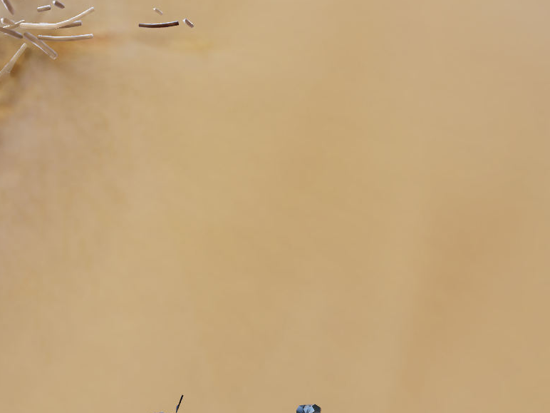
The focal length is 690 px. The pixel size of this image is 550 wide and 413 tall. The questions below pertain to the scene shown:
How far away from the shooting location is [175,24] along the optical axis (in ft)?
0.955

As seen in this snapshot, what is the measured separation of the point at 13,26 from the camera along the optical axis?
0.302 meters

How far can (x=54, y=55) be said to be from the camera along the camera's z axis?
299 mm

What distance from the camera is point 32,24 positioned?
0.297m

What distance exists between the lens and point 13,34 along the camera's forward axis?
0.297 meters

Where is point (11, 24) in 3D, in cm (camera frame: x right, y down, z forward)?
(-11.4, -7.9, 29.7)

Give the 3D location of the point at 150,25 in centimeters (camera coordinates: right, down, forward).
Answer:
(-5.3, -7.7, 29.1)

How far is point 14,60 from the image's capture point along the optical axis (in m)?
0.304

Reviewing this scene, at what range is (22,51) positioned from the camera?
0.308m

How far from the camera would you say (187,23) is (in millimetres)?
289

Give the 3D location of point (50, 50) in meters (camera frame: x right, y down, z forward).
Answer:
(-0.099, -0.068, 0.300)

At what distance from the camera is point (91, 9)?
28.7cm
